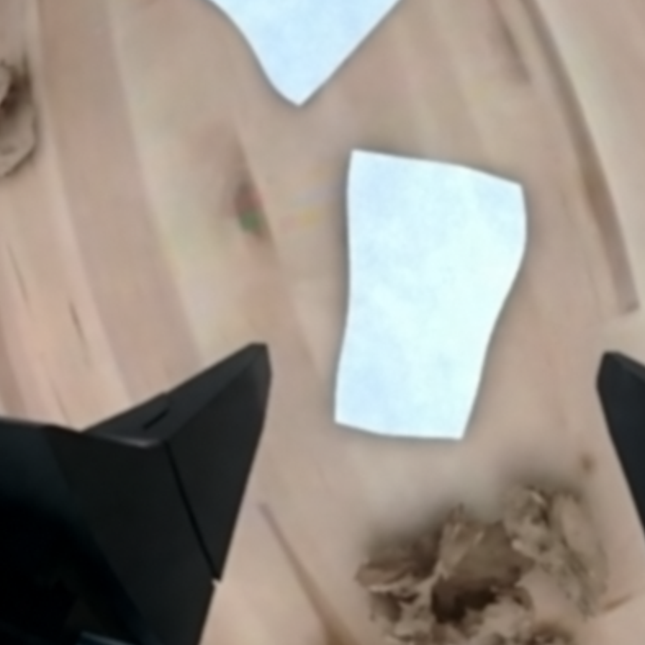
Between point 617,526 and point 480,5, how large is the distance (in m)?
0.237

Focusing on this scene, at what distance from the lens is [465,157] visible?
161 millimetres

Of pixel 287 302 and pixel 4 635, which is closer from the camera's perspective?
pixel 4 635

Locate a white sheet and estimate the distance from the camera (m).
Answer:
[406,362], 0.173 m

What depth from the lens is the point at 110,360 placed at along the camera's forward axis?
7.74 inches

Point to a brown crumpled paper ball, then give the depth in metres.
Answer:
(419, 591), 0.156 metres

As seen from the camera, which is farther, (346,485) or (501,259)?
(346,485)

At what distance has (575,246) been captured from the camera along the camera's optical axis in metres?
0.159

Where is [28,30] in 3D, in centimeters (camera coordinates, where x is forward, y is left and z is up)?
(18.2, 16.1, 14.9)

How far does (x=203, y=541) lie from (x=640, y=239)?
0.181 m

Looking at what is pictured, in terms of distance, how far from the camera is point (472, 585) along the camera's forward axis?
0.589 feet

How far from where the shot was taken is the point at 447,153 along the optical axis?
0.531 feet

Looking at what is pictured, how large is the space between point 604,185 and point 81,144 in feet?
0.733

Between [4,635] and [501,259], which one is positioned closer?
[4,635]

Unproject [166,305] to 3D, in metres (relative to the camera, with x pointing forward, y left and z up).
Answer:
(0.188, 0.065, 0.007)

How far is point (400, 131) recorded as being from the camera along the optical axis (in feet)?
0.536

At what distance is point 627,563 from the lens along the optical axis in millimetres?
174

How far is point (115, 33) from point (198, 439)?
0.643ft

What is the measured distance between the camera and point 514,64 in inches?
5.98
